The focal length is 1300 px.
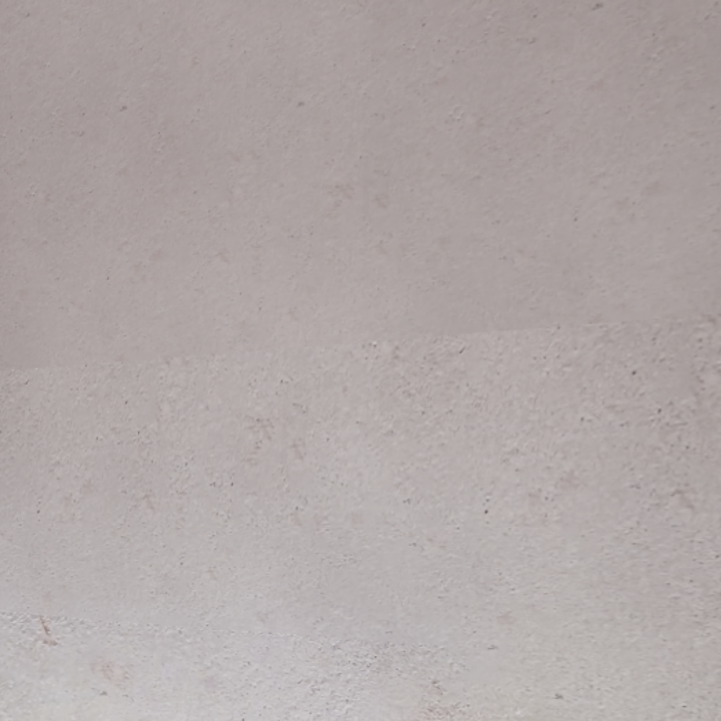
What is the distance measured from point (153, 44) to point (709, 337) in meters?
0.58

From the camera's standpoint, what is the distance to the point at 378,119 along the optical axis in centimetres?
110.9

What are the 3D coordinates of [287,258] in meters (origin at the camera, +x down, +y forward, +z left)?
(-0.087, 1.136, 0.064)

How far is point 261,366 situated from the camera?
113.6 cm

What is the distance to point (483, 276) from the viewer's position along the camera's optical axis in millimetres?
1050

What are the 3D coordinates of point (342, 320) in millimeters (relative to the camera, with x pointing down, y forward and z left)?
(-33, 1104, 16)

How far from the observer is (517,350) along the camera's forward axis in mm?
1028

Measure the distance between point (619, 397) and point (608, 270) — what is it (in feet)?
0.31

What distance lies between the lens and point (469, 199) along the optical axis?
1.06m

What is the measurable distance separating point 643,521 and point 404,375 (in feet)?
0.74

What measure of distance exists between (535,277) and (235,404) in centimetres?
28.6

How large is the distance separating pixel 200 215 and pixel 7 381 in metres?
0.27

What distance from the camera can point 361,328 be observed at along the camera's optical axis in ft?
3.59

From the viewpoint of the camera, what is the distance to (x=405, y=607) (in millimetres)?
1035

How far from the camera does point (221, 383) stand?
1.15 meters

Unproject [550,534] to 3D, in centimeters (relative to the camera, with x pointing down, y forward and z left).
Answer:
(13.1, 99.1, -14.2)

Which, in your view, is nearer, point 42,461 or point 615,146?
point 615,146

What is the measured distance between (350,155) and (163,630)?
444 mm

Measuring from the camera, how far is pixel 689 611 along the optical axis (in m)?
0.94
